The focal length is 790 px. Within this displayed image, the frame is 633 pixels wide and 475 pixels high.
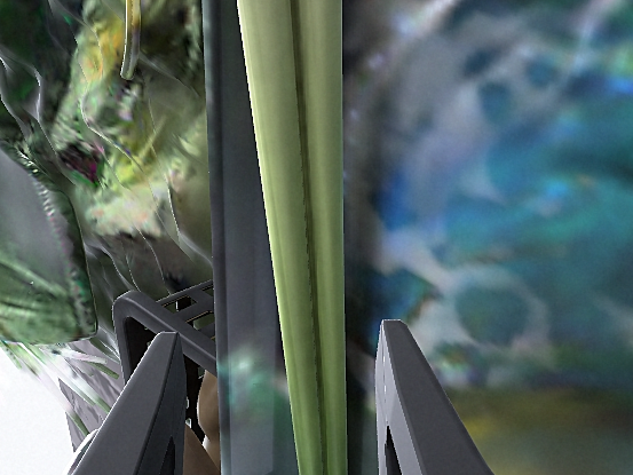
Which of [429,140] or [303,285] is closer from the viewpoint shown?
[429,140]

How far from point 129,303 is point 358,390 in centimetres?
30.7

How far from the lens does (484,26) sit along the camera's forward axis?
0.17m

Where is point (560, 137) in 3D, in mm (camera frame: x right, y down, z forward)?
(52, -21, 171)

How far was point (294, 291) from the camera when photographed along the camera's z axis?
21.6 cm

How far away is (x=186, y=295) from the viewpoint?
1.869 ft

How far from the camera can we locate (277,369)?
0.934 feet

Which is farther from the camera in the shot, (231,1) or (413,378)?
(231,1)

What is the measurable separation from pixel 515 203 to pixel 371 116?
4.2 cm

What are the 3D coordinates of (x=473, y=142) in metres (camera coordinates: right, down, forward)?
(0.036, -0.022, 0.185)

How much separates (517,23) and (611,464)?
115mm

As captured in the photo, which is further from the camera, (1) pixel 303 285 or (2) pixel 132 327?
(2) pixel 132 327

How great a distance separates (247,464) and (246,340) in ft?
0.23

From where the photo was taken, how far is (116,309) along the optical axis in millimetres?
553

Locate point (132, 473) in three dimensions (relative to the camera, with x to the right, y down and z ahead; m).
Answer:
(-0.021, 0.027, 0.090)

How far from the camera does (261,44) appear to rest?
0.17m

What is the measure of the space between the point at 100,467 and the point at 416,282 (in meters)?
0.14

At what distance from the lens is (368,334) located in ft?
0.80

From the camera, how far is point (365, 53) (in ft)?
0.63

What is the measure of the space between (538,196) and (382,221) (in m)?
0.05

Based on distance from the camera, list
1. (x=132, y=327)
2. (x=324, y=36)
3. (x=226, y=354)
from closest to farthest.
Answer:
(x=324, y=36) → (x=226, y=354) → (x=132, y=327)

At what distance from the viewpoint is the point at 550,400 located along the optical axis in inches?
8.22

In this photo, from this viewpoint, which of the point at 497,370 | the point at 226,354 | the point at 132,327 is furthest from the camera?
the point at 132,327
